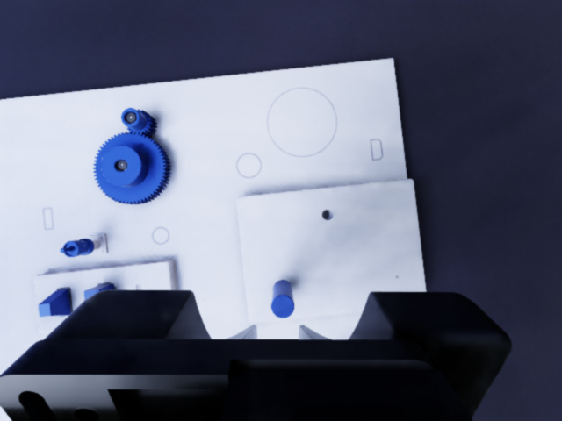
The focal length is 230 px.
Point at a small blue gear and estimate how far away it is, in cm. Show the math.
Location: (143, 119)
Edges: (137, 134), (141, 110)
Size in the image = √((141 − 137)² + (134 − 110)²) = 24 px
Actual size ≈ 2.1 cm
Distance = focal length × actual size / size in the image = 230 × 2.1 / 24 = 20.1 cm
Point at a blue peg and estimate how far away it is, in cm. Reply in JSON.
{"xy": [282, 301], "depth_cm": 15.5}
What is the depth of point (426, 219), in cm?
21.2
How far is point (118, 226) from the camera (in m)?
0.206
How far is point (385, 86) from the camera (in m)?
0.207
